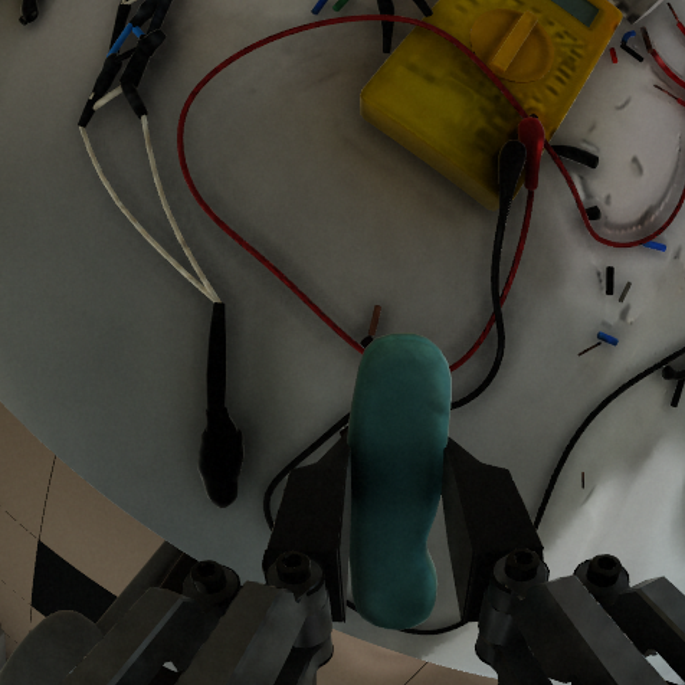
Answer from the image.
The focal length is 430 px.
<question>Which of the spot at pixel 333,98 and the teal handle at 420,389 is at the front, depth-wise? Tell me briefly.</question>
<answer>Looks like the teal handle at 420,389.</answer>
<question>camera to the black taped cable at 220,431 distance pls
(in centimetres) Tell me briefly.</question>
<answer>Somewhere near 17.9 cm.</answer>
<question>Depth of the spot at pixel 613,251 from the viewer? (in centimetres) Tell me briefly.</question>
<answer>About 17.7 cm.</answer>
